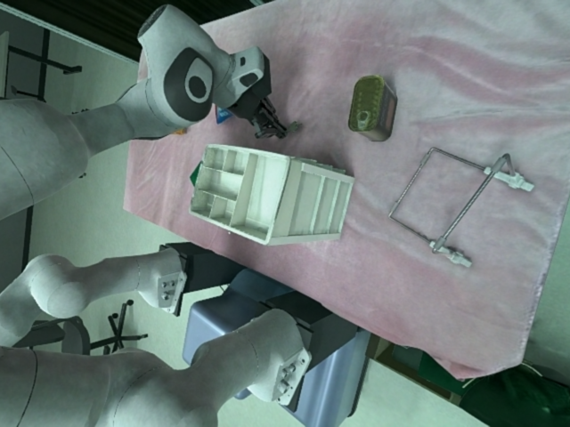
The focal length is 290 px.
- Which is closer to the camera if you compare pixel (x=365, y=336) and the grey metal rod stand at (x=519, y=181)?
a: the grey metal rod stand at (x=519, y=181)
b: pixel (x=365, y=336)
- a: the grey metal rod stand at (x=519, y=181)
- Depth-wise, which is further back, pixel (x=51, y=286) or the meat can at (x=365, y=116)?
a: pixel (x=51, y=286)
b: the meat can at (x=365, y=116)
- a: pixel (x=51, y=286)
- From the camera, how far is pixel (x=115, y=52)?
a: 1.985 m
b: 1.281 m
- b: 1.281 m
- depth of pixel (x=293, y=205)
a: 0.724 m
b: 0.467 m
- b: 0.467 m
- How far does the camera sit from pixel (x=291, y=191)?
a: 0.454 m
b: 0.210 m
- a: 0.454 m
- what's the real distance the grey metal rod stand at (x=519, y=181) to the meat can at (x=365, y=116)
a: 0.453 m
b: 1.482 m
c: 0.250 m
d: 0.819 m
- c: 0.250 m
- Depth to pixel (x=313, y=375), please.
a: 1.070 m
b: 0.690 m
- a: 1.070 m
